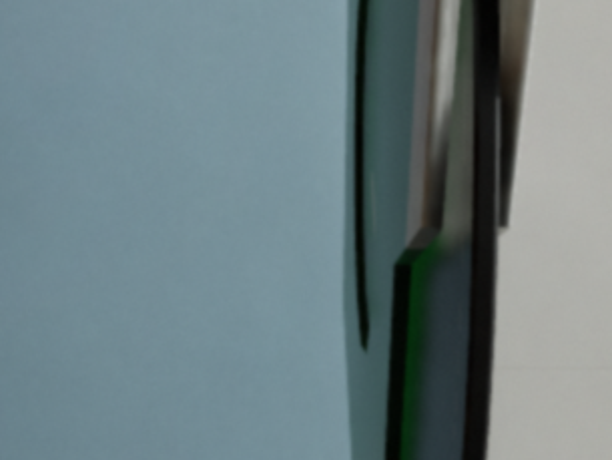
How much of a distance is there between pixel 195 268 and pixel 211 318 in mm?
34

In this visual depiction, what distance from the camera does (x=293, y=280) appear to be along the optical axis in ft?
1.88

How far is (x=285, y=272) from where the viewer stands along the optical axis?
57.4 centimetres

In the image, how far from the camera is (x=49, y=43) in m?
0.60

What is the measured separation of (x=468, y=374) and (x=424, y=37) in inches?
1.15

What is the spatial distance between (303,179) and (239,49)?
103mm

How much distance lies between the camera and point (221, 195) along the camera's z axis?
584 mm

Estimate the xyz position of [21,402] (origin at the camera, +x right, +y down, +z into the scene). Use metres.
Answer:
(-0.163, 0.099, 0.517)

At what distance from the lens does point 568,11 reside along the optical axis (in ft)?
2.57

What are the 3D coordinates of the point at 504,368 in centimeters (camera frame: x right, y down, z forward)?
(14.7, 10.3, 66.8)

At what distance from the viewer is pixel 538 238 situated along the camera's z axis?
70.7 centimetres

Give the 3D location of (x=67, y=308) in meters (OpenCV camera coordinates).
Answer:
(-0.142, 0.047, 0.540)

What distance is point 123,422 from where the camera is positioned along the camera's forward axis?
1.712 ft

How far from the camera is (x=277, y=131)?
0.61 meters

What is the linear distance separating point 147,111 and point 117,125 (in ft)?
0.07

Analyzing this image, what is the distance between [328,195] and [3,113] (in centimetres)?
21.3

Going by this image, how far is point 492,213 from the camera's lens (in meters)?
0.07
